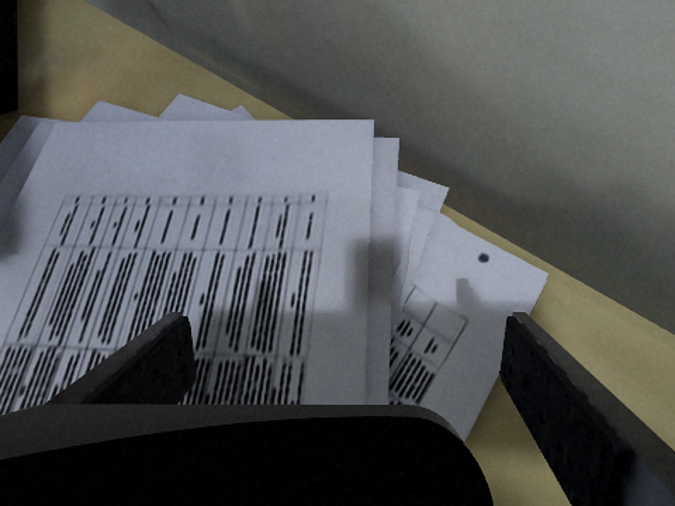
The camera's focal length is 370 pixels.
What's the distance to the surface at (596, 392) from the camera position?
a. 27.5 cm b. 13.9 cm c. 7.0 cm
c. 7.0 cm
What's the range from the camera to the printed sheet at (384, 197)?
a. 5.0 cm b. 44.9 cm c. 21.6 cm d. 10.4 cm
c. 21.6 cm
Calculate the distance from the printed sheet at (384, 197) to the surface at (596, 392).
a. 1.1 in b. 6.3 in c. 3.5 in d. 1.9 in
b. 6.3 in
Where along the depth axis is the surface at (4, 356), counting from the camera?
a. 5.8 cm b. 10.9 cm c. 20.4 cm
c. 20.4 cm
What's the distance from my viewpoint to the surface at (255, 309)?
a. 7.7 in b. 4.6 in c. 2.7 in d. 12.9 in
a. 7.7 in
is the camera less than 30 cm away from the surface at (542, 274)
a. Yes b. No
a. Yes
